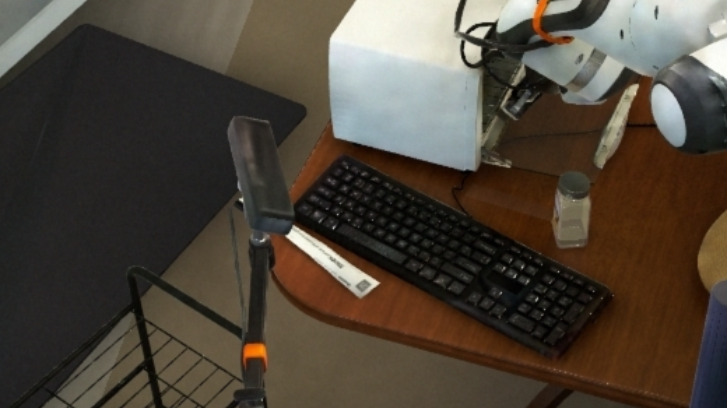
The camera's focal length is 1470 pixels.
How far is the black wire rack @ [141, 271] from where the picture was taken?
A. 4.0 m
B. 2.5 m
B
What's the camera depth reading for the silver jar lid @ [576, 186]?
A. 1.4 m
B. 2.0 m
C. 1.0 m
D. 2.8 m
B
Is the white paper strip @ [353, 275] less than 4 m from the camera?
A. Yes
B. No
A
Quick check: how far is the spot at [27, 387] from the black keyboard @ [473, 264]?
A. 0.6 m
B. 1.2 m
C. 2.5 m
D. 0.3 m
B
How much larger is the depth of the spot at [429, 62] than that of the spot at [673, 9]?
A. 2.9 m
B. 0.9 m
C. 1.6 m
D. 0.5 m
D
